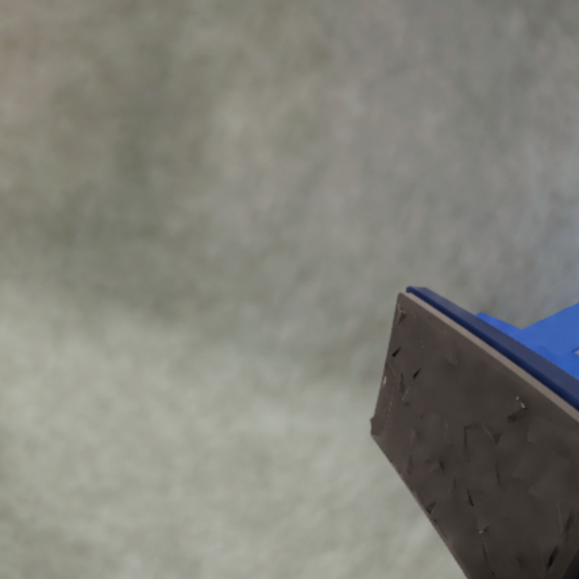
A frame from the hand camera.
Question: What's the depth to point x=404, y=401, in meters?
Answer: 0.087 m

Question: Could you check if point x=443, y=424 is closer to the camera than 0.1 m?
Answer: yes

